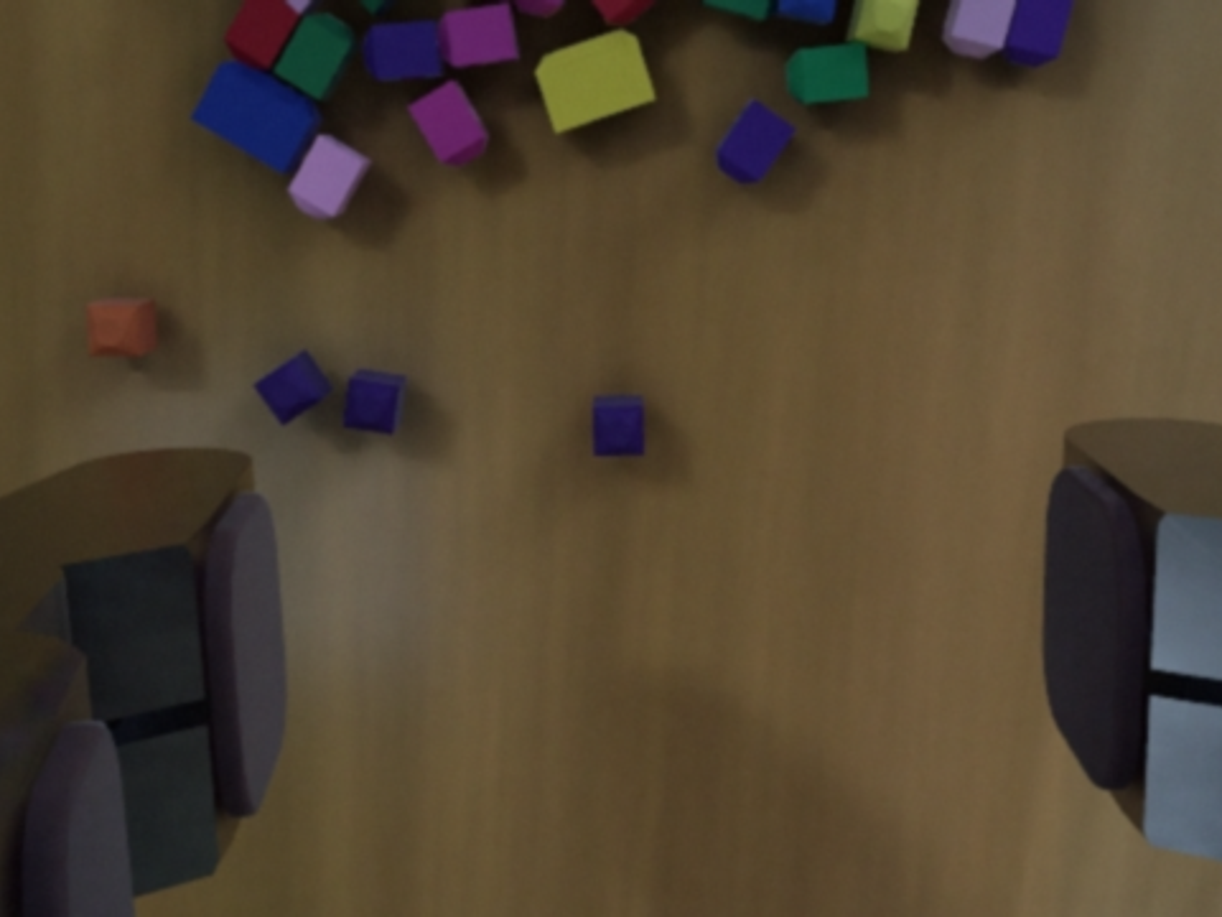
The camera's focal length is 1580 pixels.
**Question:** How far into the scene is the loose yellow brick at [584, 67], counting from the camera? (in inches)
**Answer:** It's about 9.4 inches away.

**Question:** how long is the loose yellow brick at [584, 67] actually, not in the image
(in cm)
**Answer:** 1.6 centimeters end to end.

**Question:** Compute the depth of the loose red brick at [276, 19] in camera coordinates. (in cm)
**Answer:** It's 23.8 centimeters away.

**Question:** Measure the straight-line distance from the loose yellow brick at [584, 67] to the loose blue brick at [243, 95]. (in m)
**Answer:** 0.052 meters or so.

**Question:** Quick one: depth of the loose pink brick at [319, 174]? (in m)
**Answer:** The depth is 0.243 meters.

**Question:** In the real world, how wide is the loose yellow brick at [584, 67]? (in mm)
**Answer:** 11 millimeters

